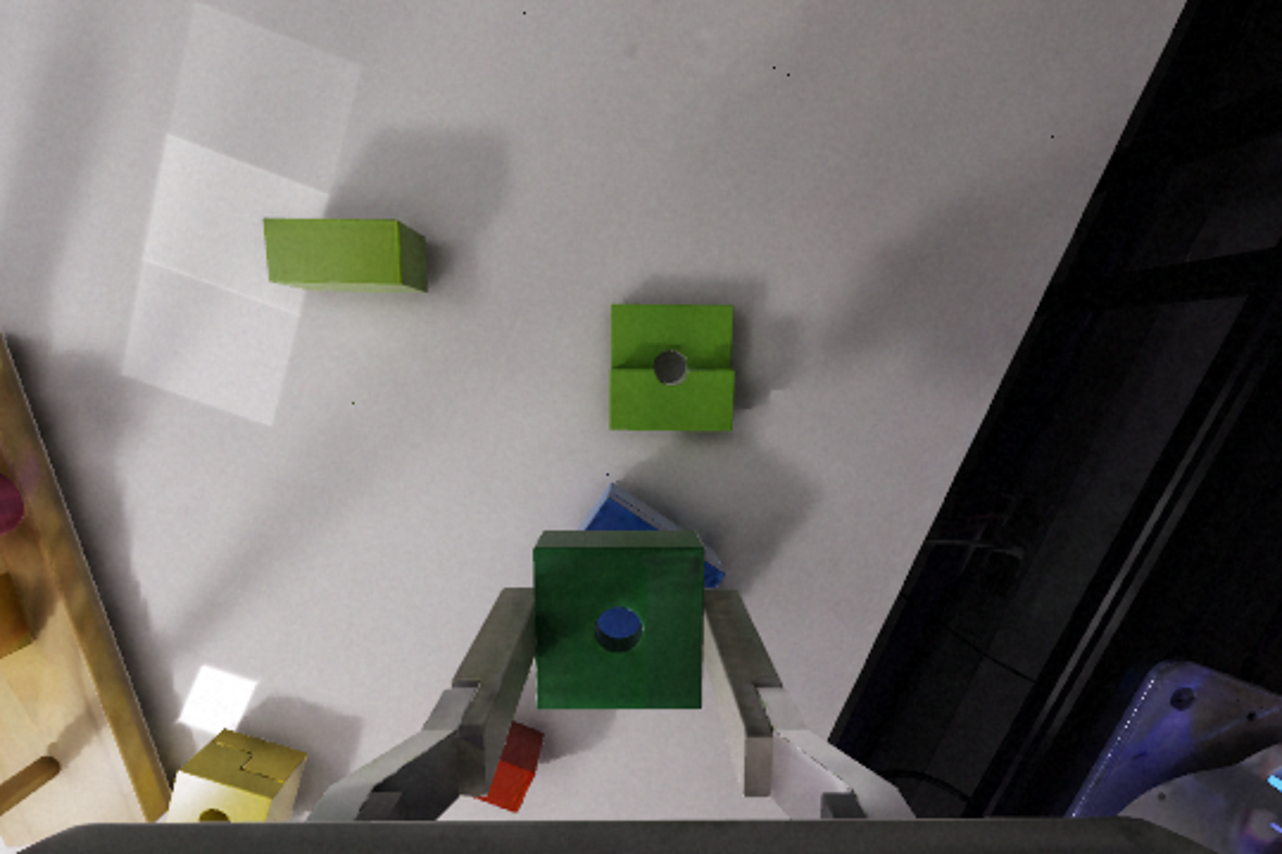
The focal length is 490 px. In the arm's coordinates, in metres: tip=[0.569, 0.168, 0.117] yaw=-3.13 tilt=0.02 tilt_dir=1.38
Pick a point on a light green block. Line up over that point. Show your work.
Light green block: at (633, 400)
Where the gripper would land: (621, 561)
Gap right in the picture ≈ 0.007 m
Gap up in the picture ≈ 0.076 m
Picture right, in the arm's axes = (cos(yaw), sin(yaw)) = (cos(-3.13), sin(-3.13)) = (-1.000, -0.012)
Picture up, in the arm's axes = (-sin(yaw), cos(yaw)) = (0.012, -1.000)
Move = gap right × picture right + gap up × picture up = 0.007 × (-1.000, -0.012) + 0.076 × (0.012, -1.000) = (-0.006, -0.076) m
New position = tip + move = (0.569, 0.168) + (-0.006, -0.076) = (0.563, 0.092) m
Distance to move = √((-0.006)² + (-0.076)²) = 0.076 m
Lined up before moving (within 0.02 m)? 0.076 ≥ 0.02, so no
